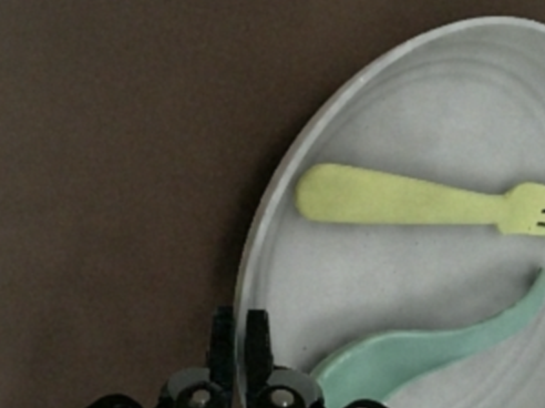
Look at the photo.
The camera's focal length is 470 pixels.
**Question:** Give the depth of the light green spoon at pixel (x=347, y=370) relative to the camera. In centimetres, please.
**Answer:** 20.0 cm

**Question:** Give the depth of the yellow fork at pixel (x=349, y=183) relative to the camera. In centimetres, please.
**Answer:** 16.6 cm

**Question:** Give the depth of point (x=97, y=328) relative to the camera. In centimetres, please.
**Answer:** 16.0 cm

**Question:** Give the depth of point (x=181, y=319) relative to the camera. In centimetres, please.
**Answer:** 17.7 cm

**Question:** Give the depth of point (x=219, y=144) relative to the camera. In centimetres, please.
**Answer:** 16.4 cm

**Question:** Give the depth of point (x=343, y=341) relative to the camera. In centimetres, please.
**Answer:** 20.0 cm

